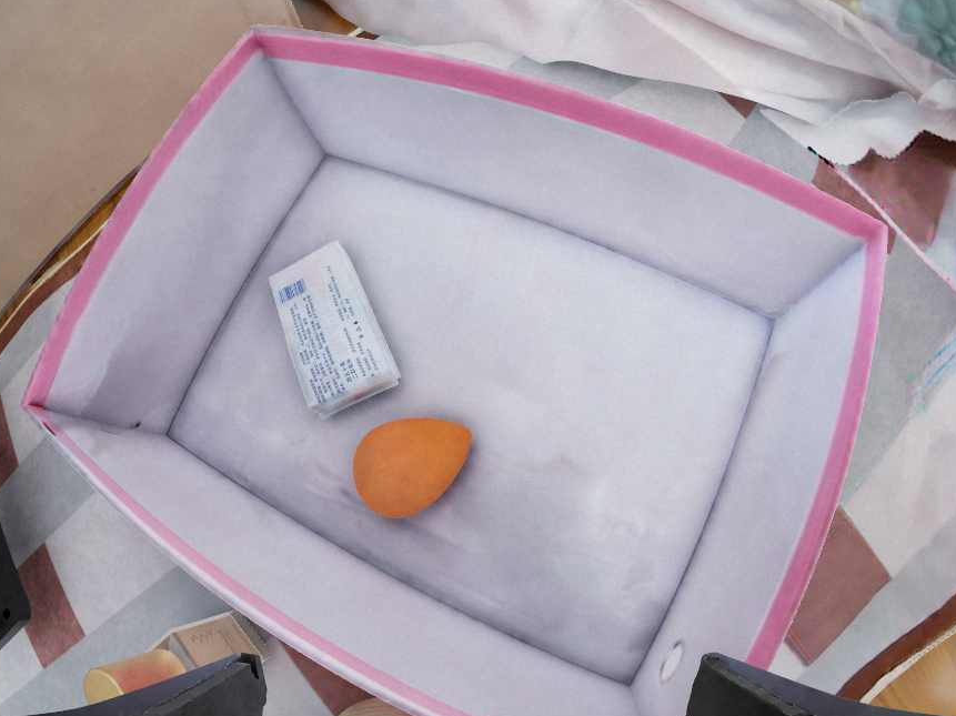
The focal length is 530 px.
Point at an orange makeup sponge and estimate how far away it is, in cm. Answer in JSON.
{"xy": [391, 459], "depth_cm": 21.5}
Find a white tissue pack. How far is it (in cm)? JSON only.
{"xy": [324, 285], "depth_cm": 25.6}
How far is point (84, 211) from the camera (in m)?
0.322
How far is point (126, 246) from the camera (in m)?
0.194
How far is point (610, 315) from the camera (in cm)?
25.7
